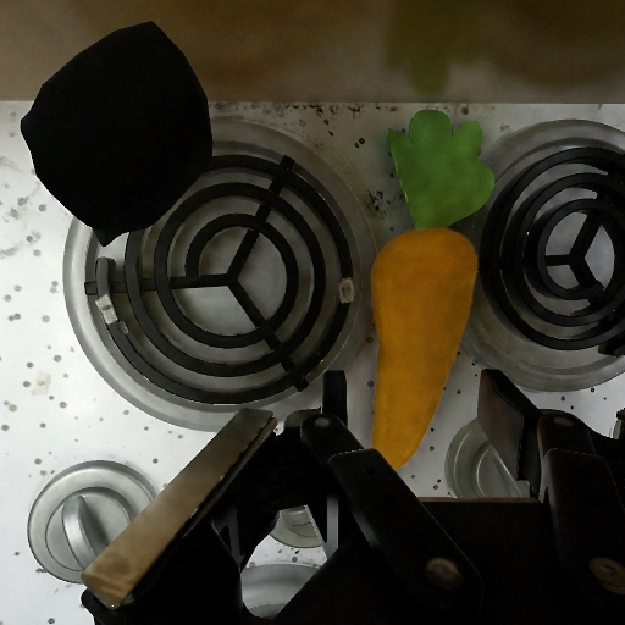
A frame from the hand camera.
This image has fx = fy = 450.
The distance from the camera to point <243, 36> is 143 millimetres.
The distance from the camera to the carrot plush at <419, 326> is 177 millimetres.
The distance from the camera to point <360, 486> is 89 millimetres.
The distance from the camera to point <578, 294> is 211 millimetres.
